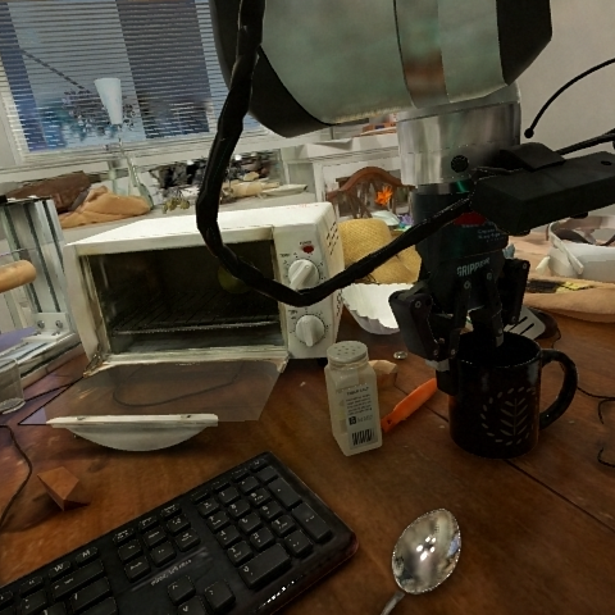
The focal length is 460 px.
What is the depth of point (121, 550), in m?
0.351
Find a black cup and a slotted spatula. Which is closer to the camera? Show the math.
Black cup: at (509, 387), depth ≈ 39.7 cm
Slotted spatula: at (395, 415), depth ≈ 49.6 cm
Compare the depths: 39.7 < 49.6
Answer: black cup
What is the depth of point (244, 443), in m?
0.499
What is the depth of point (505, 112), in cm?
30.9
